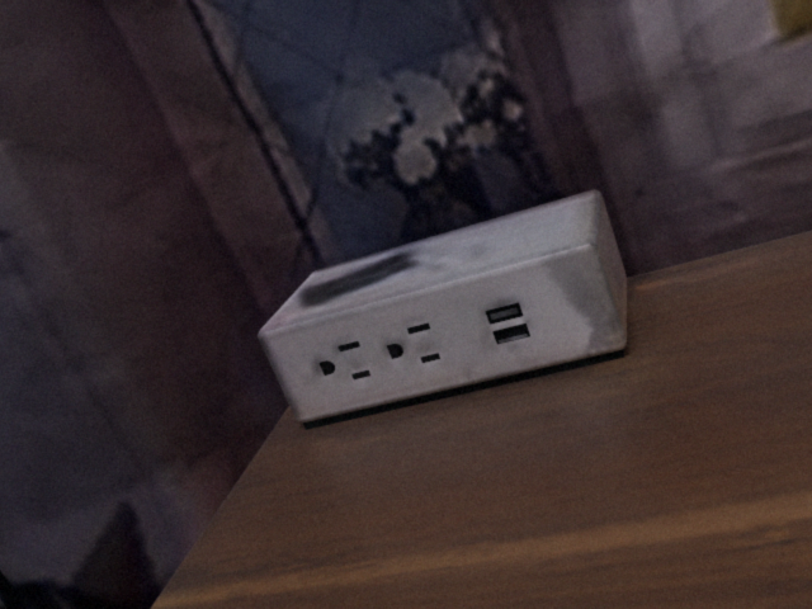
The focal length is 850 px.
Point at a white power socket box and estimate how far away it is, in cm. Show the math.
Location: (511, 297)
Edge pixels: (274, 370), (623, 268)
Span in pixels = sqrt((623 - 274)^2 + (370 - 268)^2) = 364 px
Real span: about 14.4 cm
Depth = focal length * real span / span in pixels = 850 * 14.4 / 364 = 33.6 cm
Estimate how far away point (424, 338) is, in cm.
32.4
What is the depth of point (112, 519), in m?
0.454
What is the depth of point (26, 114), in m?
0.382
